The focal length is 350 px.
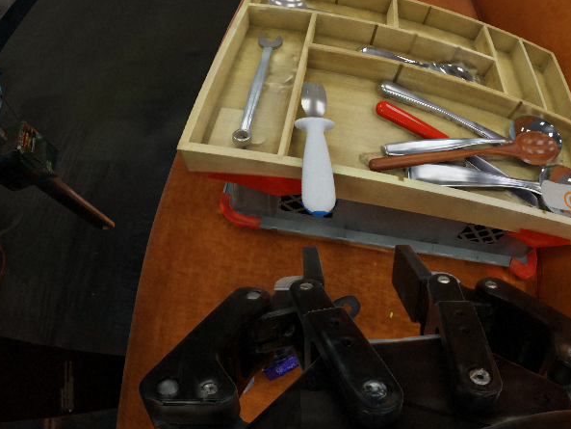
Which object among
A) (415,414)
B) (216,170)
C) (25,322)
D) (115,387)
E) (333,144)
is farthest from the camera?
(25,322)

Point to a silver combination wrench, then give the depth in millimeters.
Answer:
(254,97), 328 millimeters

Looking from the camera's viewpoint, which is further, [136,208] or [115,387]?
[136,208]

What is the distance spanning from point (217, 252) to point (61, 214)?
31.43 inches

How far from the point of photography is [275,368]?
0.311 meters

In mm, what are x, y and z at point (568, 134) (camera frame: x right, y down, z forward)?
(360, -109, 337)

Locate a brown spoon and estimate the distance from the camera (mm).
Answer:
(536,141), 315 mm

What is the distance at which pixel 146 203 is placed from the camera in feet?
3.035

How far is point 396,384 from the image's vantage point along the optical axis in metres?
0.067

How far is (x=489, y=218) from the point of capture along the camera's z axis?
0.938 feet

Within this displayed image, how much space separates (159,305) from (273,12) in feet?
1.215

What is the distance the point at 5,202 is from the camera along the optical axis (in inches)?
37.30

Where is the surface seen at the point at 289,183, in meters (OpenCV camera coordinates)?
(0.003, -0.026, 0.297)

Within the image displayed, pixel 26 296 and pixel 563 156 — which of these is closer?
pixel 563 156

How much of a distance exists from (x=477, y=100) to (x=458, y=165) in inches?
3.76

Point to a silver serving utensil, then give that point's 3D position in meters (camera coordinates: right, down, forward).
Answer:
(406, 147), at (0.114, -0.065, 0.312)

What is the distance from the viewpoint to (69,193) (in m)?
0.241

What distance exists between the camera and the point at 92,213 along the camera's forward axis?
28.1cm

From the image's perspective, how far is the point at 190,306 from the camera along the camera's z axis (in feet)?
1.253

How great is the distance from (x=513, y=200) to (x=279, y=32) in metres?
0.325
